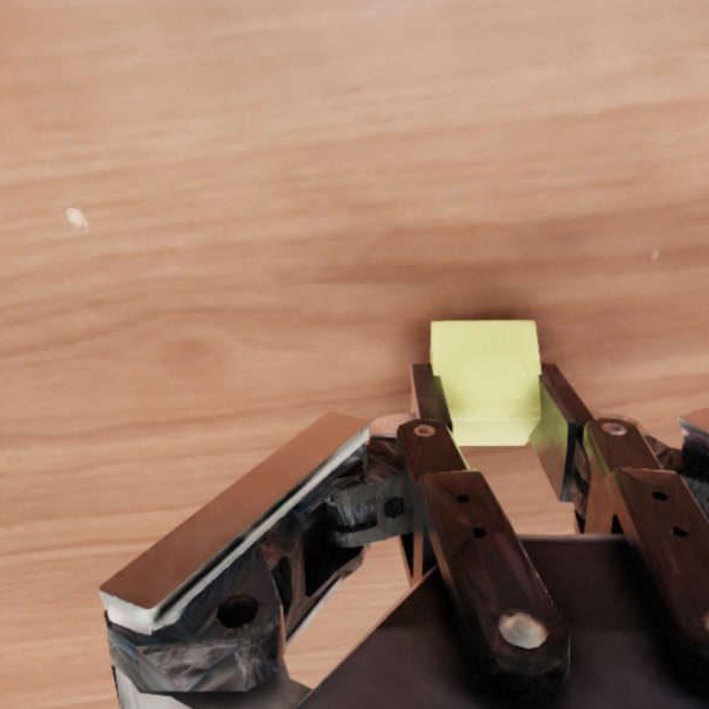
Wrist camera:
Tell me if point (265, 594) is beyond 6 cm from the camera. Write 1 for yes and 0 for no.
1
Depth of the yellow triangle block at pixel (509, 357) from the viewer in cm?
Approximately 16.1 cm.
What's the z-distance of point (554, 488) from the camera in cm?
It's 14.6 cm away.
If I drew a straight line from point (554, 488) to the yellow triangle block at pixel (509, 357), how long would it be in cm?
Best guess: 3.6 cm.
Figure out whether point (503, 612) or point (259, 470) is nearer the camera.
Going with point (503, 612).
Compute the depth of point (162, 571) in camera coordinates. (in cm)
About 8.5 cm from the camera.
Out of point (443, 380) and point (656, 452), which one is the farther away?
My answer is point (443, 380).
